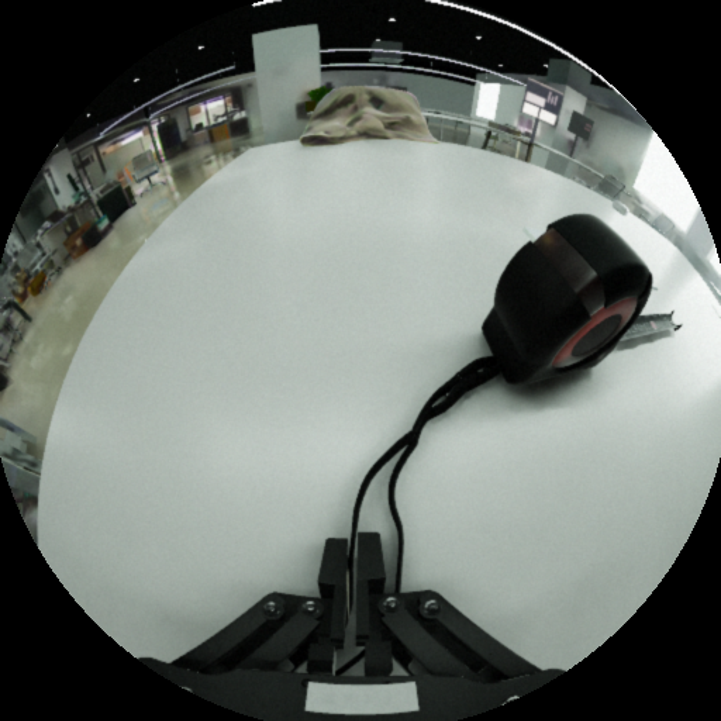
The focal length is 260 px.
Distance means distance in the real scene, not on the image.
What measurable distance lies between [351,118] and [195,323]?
73.6 cm

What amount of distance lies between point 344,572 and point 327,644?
0.024 m

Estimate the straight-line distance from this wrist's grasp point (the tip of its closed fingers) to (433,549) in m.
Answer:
0.033

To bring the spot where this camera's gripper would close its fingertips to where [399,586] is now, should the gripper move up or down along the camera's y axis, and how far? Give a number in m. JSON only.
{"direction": "down", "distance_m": 0.017}

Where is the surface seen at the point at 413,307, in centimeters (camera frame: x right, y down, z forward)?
(3.1, -3.1, 14.6)

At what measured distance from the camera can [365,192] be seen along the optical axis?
9.67 inches

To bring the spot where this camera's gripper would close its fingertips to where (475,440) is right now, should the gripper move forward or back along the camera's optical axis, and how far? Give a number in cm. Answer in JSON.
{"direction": "forward", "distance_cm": 2.8}

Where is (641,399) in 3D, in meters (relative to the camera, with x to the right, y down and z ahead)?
(0.212, 0.029, 0.108)

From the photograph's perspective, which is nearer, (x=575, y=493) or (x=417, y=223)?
(x=575, y=493)

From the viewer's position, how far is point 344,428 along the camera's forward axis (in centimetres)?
10.8

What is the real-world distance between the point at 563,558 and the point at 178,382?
0.723 ft

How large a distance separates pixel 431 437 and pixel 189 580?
5.14 inches

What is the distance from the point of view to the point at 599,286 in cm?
5.9

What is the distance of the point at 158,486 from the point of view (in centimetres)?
8.8

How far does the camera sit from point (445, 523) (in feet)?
0.280

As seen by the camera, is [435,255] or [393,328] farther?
[435,255]

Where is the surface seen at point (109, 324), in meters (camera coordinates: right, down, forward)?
(-0.219, -0.031, 0.146)

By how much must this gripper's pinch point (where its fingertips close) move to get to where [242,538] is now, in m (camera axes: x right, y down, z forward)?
(-0.046, 0.009, 0.005)

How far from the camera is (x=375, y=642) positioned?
33 millimetres

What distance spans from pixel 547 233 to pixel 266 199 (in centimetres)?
28.5

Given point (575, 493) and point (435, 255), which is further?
point (435, 255)

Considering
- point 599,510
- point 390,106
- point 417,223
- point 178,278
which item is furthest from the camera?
point 390,106

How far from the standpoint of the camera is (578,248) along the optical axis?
0.207 feet

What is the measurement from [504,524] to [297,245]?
0.718 ft

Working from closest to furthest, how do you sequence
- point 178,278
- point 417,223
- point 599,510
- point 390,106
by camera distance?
point 599,510, point 178,278, point 417,223, point 390,106

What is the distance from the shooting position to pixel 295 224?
0.667ft

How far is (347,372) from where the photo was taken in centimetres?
12.3
